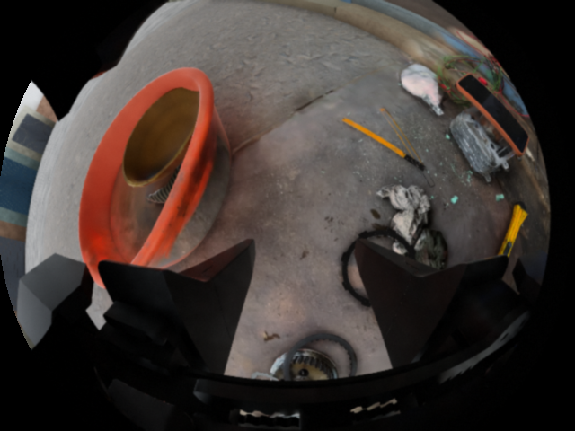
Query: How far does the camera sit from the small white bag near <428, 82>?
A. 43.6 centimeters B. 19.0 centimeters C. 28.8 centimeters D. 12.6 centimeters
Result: C. 28.8 centimeters
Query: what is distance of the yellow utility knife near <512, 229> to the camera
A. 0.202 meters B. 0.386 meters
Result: A. 0.202 meters
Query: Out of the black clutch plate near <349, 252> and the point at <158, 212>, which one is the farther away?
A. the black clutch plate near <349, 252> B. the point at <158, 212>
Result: B. the point at <158, 212>
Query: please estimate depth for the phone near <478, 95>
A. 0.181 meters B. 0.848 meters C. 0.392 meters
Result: A. 0.181 meters
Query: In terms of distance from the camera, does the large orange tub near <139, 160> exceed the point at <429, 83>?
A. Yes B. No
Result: A. Yes
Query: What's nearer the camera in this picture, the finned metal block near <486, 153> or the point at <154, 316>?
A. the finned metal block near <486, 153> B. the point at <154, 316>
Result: B. the point at <154, 316>
